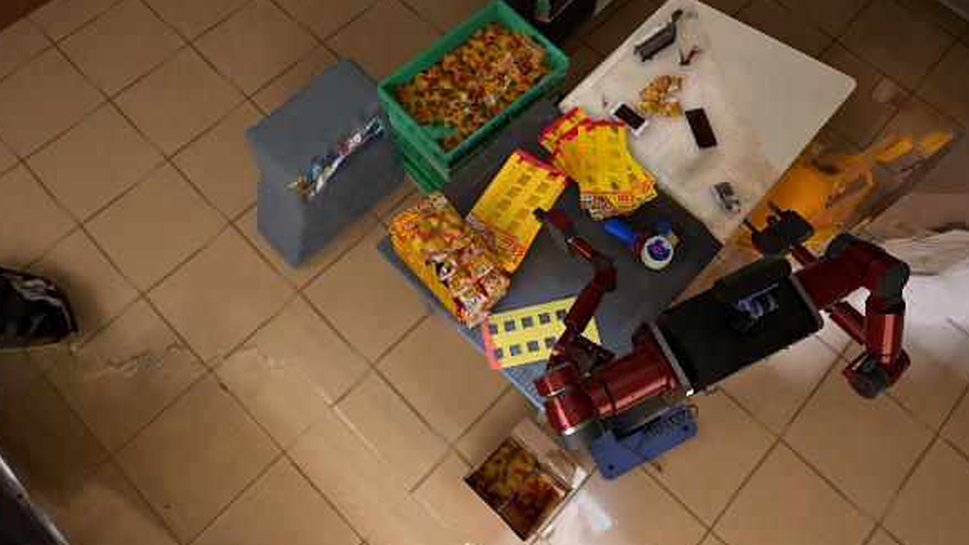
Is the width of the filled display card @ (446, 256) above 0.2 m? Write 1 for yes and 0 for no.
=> 0
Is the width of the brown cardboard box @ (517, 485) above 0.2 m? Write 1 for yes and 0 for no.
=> 1
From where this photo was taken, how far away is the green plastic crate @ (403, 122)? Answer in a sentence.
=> In this image, the depth of the green plastic crate @ (403, 122) is roughly 2.47 m.
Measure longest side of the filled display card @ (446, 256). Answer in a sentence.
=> The real-world length of the filled display card @ (446, 256) comes to approximately 0.36 m.
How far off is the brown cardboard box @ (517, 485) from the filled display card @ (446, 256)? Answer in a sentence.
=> A string stretched from the filled display card @ (446, 256) to the brown cardboard box @ (517, 485) would measure 1.02 m.
